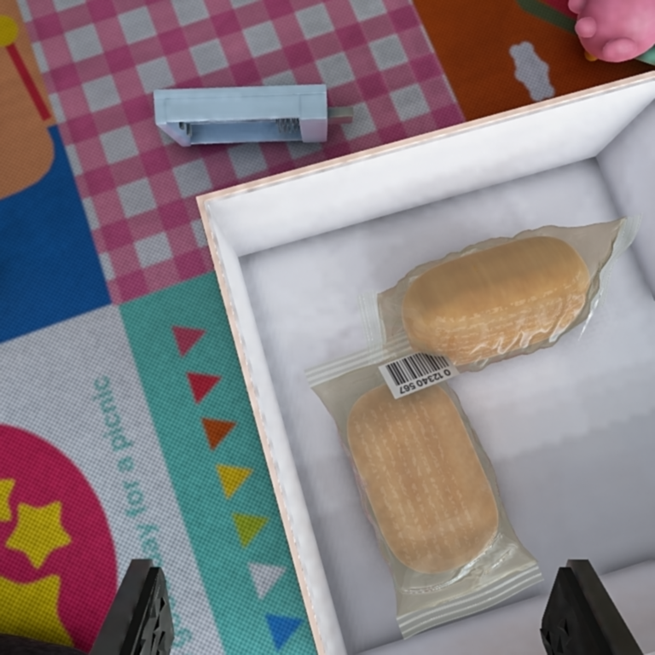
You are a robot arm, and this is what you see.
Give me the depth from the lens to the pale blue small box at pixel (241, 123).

0.260m

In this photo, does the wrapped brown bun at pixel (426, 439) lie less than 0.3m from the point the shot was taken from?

yes

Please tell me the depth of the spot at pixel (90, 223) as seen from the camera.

0.258m

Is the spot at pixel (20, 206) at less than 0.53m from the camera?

yes

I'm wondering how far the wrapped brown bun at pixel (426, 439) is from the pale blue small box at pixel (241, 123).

0.174m

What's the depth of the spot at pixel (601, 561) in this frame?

0.226m

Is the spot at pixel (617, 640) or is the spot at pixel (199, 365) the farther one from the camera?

the spot at pixel (199, 365)

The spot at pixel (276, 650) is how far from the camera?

0.223m

